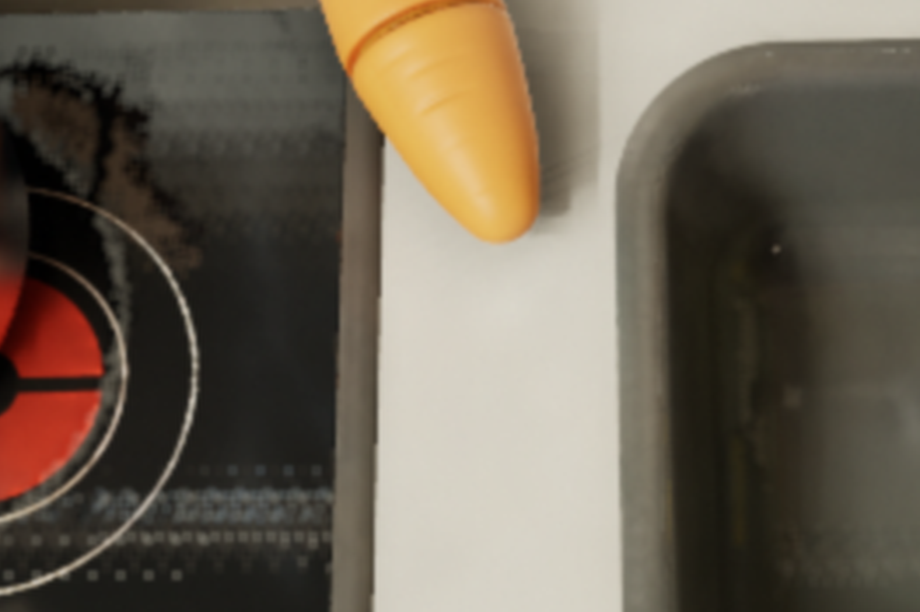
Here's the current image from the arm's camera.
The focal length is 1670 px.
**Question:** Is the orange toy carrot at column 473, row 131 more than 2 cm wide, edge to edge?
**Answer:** Yes

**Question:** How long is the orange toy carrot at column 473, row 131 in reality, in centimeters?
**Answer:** ~4.8 cm

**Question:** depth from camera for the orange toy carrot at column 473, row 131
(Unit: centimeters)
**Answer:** ~34.2 cm

